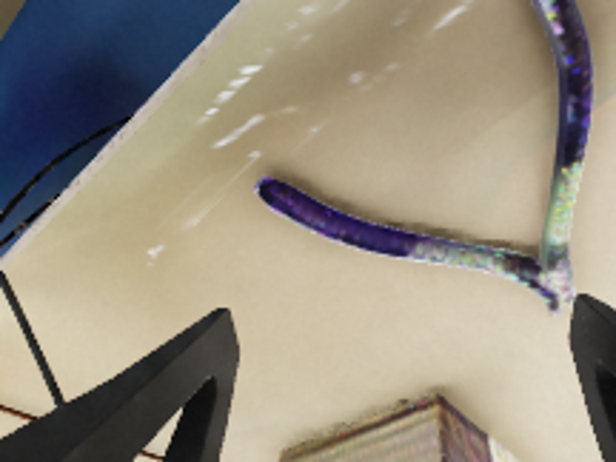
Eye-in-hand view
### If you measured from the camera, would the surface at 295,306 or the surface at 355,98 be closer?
surface at 355,98

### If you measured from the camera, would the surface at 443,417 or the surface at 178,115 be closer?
surface at 178,115

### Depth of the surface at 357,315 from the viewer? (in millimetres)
238

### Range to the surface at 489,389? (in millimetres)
269

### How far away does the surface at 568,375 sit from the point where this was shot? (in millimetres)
253

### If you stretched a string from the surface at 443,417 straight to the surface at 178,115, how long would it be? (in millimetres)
197

